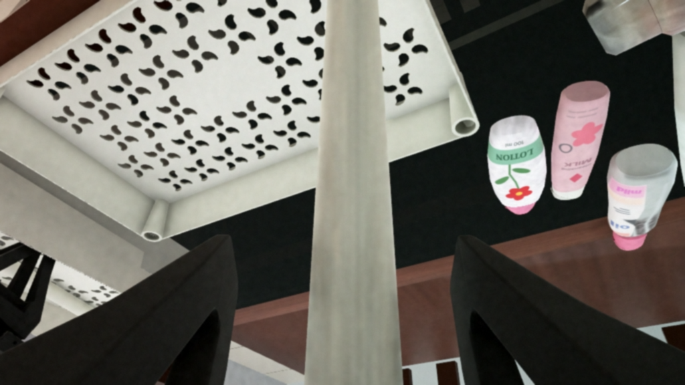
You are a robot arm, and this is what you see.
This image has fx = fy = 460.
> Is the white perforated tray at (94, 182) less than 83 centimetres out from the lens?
Yes
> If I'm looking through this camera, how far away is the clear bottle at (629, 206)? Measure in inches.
Roughly 16.6 inches from the viewpoint.
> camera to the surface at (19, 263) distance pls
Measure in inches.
Looks like 19.3 inches.
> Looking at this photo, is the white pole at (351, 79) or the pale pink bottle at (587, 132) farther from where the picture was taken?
The pale pink bottle is further.
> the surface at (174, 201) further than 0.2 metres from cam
Yes
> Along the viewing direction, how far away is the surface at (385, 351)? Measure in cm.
Its depth is about 7.4 centimetres.
